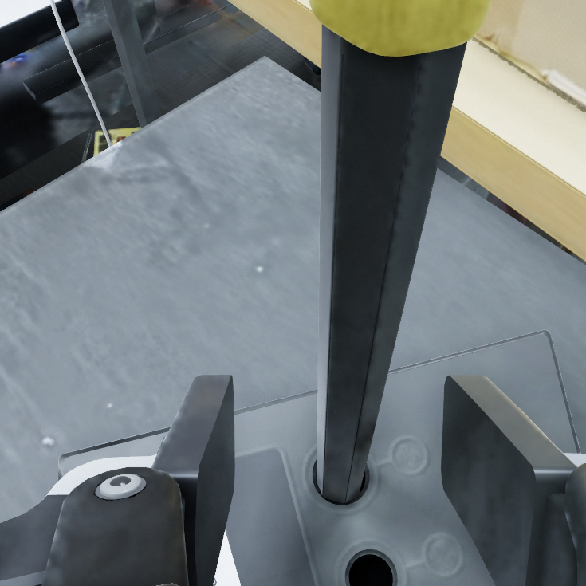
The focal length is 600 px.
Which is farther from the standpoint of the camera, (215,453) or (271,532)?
(271,532)

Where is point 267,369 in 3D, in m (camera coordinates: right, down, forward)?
(-0.009, 0.026, 0.204)

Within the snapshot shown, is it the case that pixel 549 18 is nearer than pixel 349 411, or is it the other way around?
pixel 349 411

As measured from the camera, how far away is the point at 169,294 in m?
0.222

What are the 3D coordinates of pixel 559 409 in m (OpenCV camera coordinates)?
(0.067, 0.029, 0.149)

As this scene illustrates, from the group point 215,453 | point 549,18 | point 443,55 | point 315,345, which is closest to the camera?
point 443,55

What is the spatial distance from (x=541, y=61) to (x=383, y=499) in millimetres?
192

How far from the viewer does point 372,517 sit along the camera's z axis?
138 mm

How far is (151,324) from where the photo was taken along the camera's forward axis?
0.215 m

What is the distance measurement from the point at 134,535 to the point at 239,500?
89 mm

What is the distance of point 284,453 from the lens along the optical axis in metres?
0.143

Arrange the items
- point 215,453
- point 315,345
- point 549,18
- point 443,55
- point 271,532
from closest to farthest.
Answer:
point 443,55
point 215,453
point 271,532
point 315,345
point 549,18

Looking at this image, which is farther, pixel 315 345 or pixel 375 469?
pixel 315 345

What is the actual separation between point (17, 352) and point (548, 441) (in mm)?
185

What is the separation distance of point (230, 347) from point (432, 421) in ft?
0.279

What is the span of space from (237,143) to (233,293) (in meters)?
0.080

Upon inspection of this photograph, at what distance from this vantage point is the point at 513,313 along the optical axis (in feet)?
0.703

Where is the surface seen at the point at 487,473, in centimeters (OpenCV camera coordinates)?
(2.8, 2.6, 8.7)

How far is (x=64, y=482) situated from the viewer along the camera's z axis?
74mm

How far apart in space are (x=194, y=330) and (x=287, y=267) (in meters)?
0.043

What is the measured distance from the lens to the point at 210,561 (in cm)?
8.2

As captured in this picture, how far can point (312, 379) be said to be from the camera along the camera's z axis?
202 millimetres

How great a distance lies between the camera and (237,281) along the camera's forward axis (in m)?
0.225
